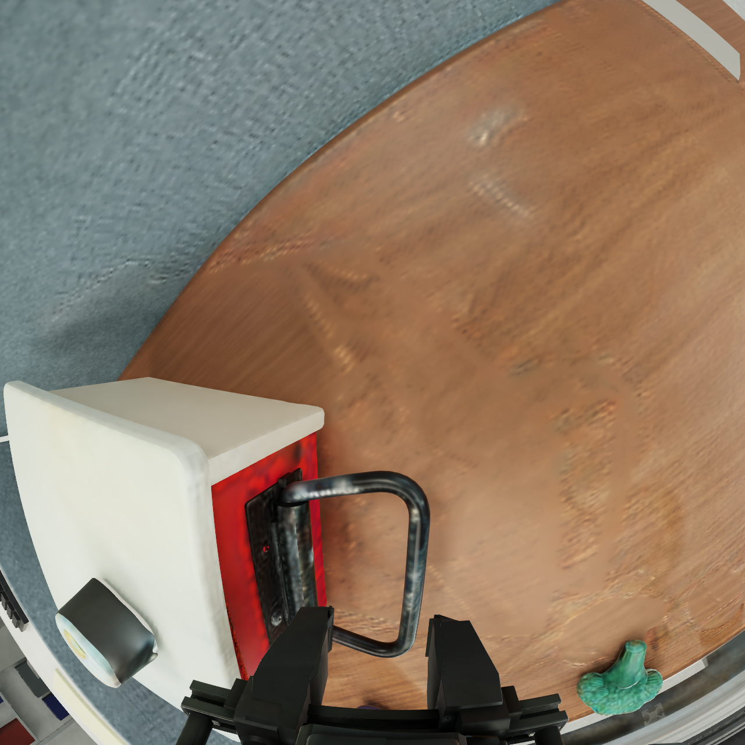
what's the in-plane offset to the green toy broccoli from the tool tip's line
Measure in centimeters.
13.8cm to the right, 9.9cm down.
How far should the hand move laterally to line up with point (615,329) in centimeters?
10.2cm to the right.
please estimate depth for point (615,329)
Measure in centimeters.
Approximately 13.8cm.
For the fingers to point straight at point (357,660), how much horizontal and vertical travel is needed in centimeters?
1.3cm to the left, 11.0cm down.
